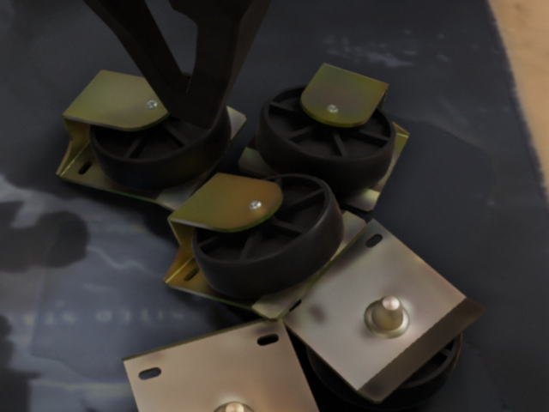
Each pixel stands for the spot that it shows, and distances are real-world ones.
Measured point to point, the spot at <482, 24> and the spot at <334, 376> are 19.4 cm apart.
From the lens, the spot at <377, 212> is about 42.9 cm away.
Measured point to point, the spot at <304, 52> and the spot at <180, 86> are 15.9 cm apart.
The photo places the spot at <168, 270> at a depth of 40.2 cm.
